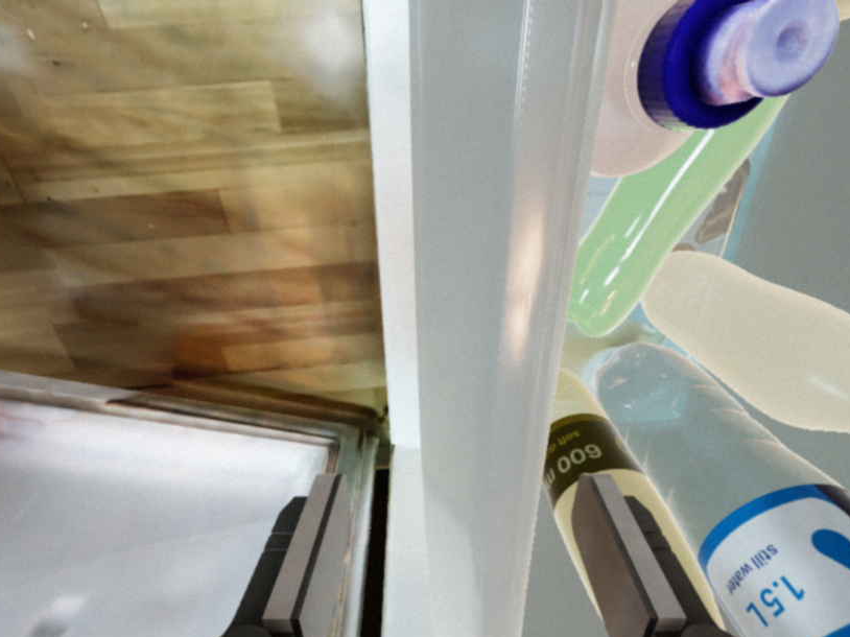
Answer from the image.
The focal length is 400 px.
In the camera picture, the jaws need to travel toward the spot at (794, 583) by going down.
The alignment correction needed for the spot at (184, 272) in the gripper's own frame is 25.6 cm to the left and 3.1 cm down.
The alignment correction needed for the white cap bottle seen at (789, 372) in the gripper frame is 15.8 cm to the right and 1.1 cm down.
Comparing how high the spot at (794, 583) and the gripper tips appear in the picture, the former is lower.
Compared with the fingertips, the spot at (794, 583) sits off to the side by 14.1 cm to the right.
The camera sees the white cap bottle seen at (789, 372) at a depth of 19.0 cm.
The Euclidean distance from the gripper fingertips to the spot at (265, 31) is 37.8 cm.
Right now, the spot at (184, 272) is 40.1 cm from the gripper tips.
